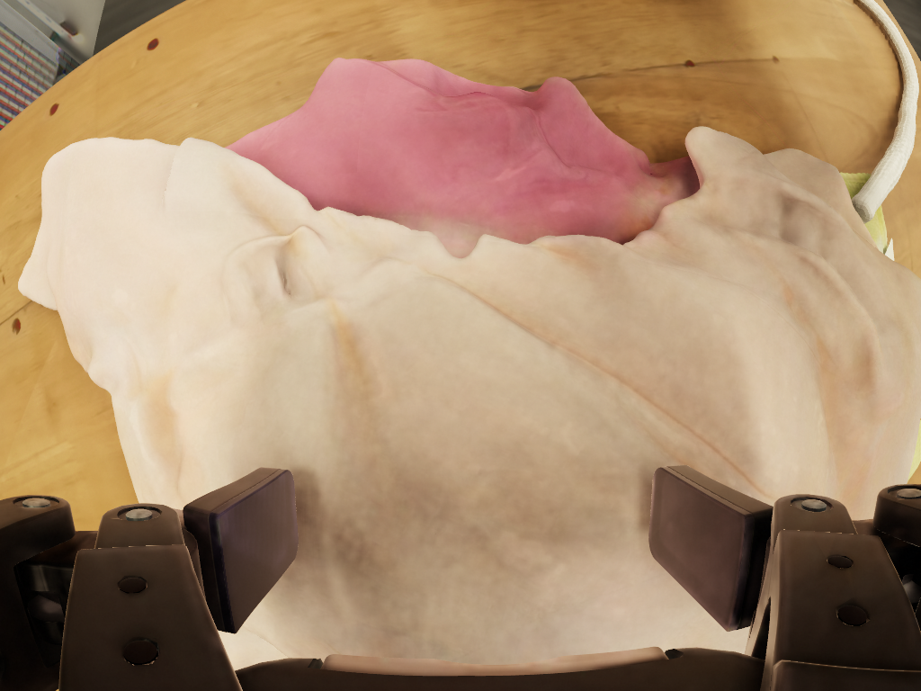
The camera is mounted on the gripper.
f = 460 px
the white rope forward offset from the gripper tips along the gripper's axis ... 1.2 in
the spot at (588, 97) target offset from the fingertips ... Right by 2.1 in, up by 5.8 in and forward by 2.7 in
the white rope left or right of hand ... Right
fingertips to the spot at (854, 489) along approach axis ... 0.4 in
fingertip-to-spot at (371, 256) distance ... 3.2 in
